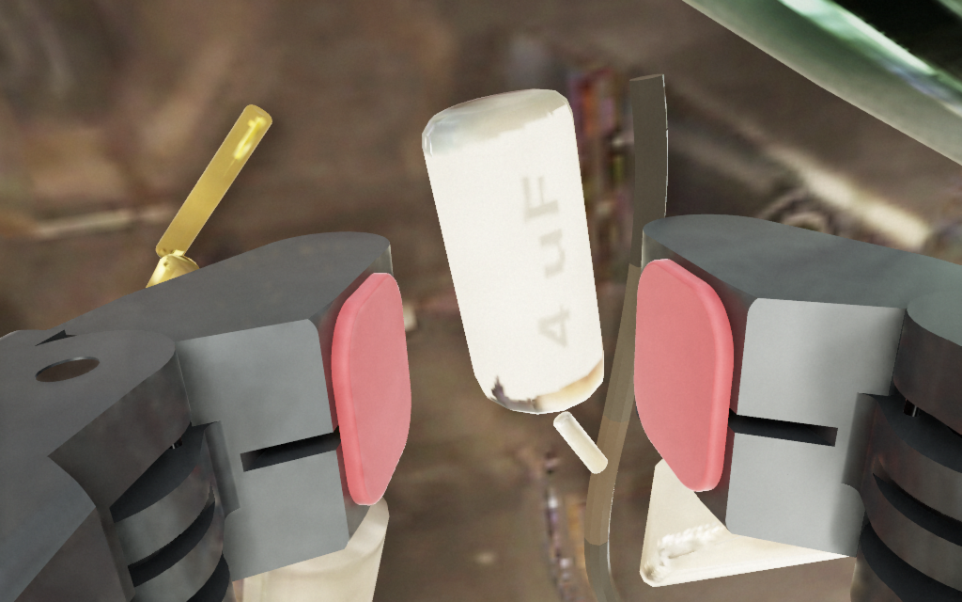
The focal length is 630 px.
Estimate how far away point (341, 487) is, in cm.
9.2
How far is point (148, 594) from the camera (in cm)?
6.8
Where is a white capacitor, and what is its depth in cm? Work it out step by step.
Position in the image: (523, 324)
Edges: (492, 95), (535, 413)
Span in the image = sqrt((535 - 492)**2 + (413 - 95)**2) = 321 px
Actual span ~ 6.1 cm
Depth = focal length * actual span / span in the image = 630 * 6.1 / 321 = 12.0 cm
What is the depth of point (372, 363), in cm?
9.7
